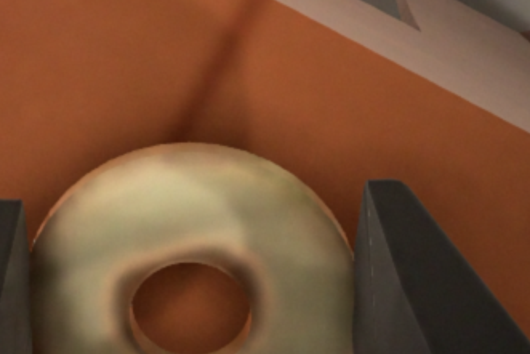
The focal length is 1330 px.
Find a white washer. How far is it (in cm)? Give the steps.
Location: (256, 205)
Opposite edges: (30, 301), (353, 301)
Apparent size = 353 - 30 = 323 px
True size ~ 2.8 cm
Distance = focal length * true size / apparent size = 1330 * 2.8 / 323 = 11.5 cm
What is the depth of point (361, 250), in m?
0.110
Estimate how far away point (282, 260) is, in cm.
11.3
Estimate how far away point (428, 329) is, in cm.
8.5
